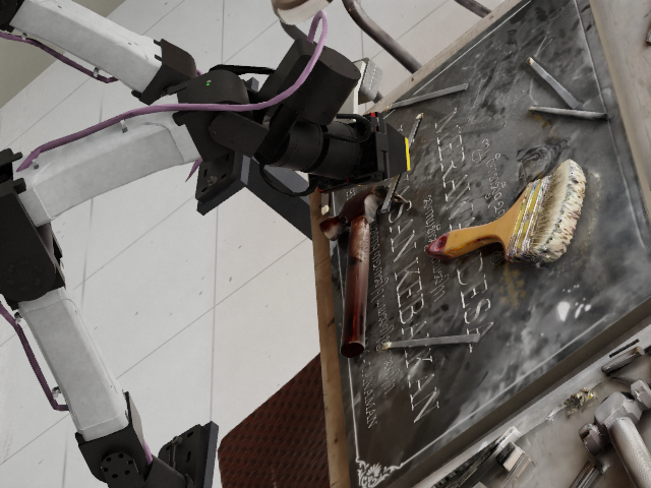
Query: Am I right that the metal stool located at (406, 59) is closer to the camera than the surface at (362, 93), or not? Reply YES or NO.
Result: NO
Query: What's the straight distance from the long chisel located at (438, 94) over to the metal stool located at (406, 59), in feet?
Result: 3.0 feet
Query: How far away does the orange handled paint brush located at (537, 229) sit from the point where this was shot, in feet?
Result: 7.2 feet
